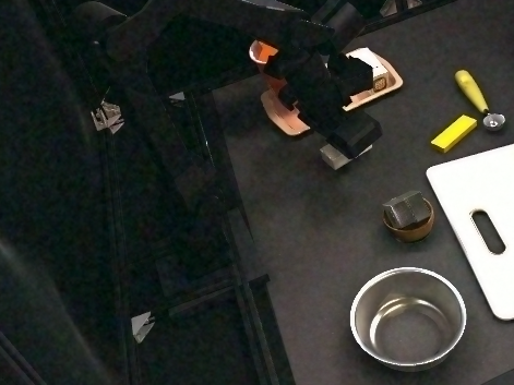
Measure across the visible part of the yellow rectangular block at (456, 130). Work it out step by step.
True span ~ 7.6 cm
Edge pixels: (435, 149), (472, 118)
Span in pixels = sqrt((472 - 435)**2 + (149 - 118)**2) = 48 px
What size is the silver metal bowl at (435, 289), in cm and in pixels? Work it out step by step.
True span ~ 12.7 cm
Edge pixels: (363, 286), (453, 348)
Span in pixels = sqrt((453 - 363)**2 + (348 - 286)**2) = 109 px
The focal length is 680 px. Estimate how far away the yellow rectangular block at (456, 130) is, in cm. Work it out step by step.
Depth = focal length * true span / span in pixels = 680 * 7.6 / 48 = 107.7 cm
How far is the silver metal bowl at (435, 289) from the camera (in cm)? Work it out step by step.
Depth = focal length * true span / span in pixels = 680 * 12.7 / 109 = 79.2 cm
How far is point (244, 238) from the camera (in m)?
0.963
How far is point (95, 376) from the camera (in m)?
0.792
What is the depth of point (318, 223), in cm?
96.9
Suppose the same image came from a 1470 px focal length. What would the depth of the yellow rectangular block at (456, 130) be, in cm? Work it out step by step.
Depth = focal length * true span / span in pixels = 1470 * 7.6 / 48 = 232.8 cm
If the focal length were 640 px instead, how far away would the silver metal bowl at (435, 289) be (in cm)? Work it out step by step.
Depth = focal length * true span / span in pixels = 640 * 12.7 / 109 = 74.6 cm
